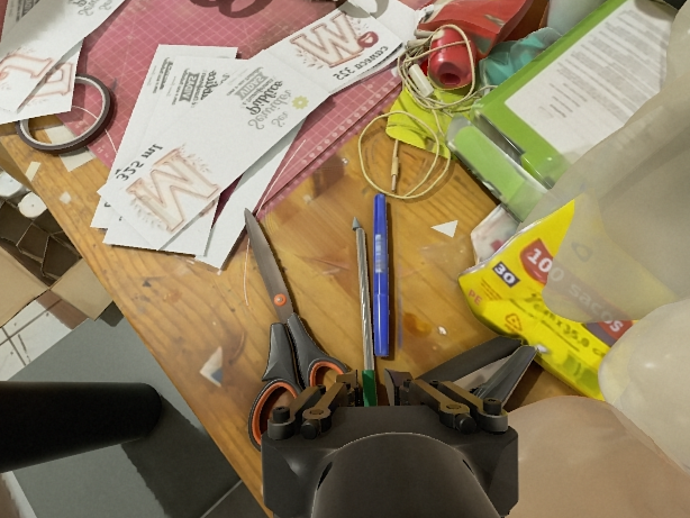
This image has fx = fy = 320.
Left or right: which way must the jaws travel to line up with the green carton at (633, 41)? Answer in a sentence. The lateral correction needed for the green carton at (633, 41) is to the right.
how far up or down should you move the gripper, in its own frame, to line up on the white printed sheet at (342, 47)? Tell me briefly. Move the gripper 30.5 centimeters up.
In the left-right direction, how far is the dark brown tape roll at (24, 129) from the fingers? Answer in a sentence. For the fingers to line up with the dark brown tape roll at (24, 129), the hand should shift 33.0 centimeters left.
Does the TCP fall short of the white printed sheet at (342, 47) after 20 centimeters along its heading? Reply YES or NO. NO
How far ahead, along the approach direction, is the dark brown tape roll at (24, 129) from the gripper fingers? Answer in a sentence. The gripper's remaining advance to be level with the dark brown tape roll at (24, 129) is 7.8 centimeters.
